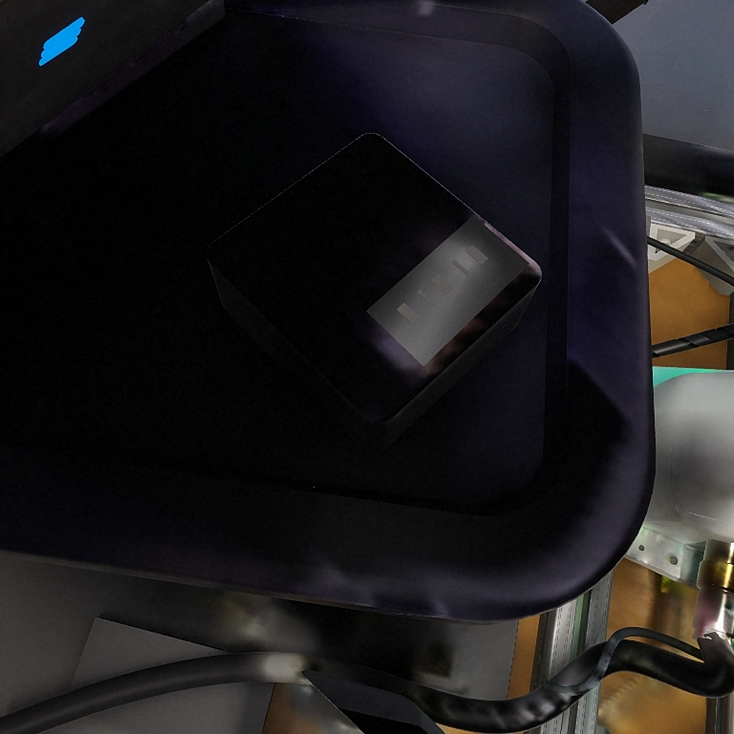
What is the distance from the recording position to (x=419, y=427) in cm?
32.1

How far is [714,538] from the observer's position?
410 mm

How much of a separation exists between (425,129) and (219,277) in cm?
17.3

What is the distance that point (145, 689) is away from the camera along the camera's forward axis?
0.445 m

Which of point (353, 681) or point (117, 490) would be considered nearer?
point (117, 490)

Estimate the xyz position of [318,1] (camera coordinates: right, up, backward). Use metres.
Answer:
(-0.031, 0.236, -0.426)

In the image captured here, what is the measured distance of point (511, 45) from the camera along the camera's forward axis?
1.400 feet

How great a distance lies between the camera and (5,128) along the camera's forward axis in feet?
0.982

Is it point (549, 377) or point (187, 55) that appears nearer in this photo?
point (549, 377)

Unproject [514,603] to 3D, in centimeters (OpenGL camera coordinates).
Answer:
(6.1, -9.7, -27.1)

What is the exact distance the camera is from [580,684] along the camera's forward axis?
1.334ft

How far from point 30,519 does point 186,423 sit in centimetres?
7.7

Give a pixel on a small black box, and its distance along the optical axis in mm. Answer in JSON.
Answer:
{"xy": [407, 291], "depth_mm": 295}

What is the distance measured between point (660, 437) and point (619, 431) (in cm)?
14.8

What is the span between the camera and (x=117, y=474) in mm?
284

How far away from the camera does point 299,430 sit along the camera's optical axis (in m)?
0.318

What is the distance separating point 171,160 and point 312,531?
9.18 inches

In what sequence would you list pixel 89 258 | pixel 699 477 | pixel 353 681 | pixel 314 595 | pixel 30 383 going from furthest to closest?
pixel 353 681 → pixel 699 477 → pixel 89 258 → pixel 30 383 → pixel 314 595
